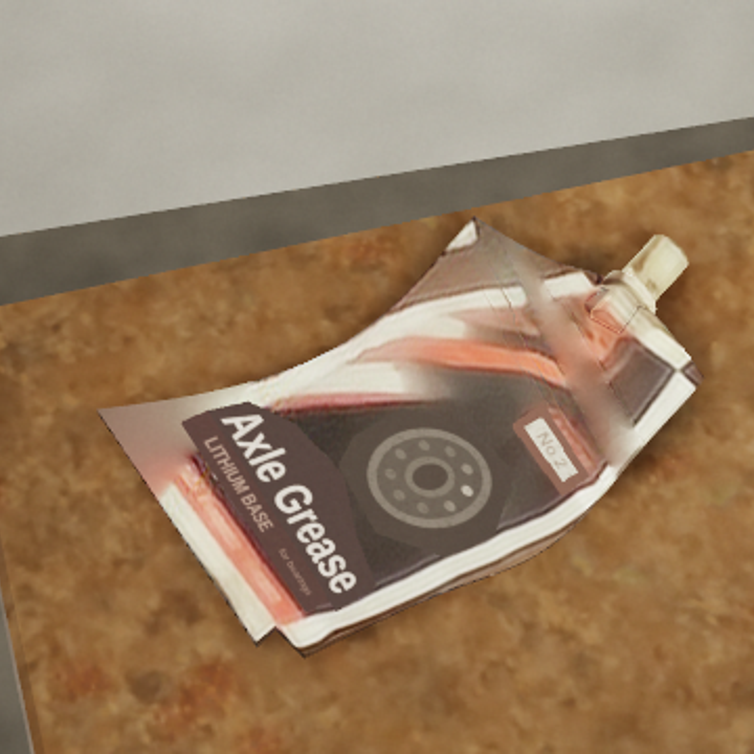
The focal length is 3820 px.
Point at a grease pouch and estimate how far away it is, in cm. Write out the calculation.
Position in the image: (262, 476)
Edges: (188, 547), (655, 309)
Size in the image = sqrt((655 - 188)^2 + (547 - 309)^2) = 524 px
Real size ≈ 17.2 cm
Depth = focal length * real size / size in the image = 3820 * 17.2 / 524 = 125.4 cm
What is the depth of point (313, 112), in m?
2.253
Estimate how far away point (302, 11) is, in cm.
218.0
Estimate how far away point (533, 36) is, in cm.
224.4
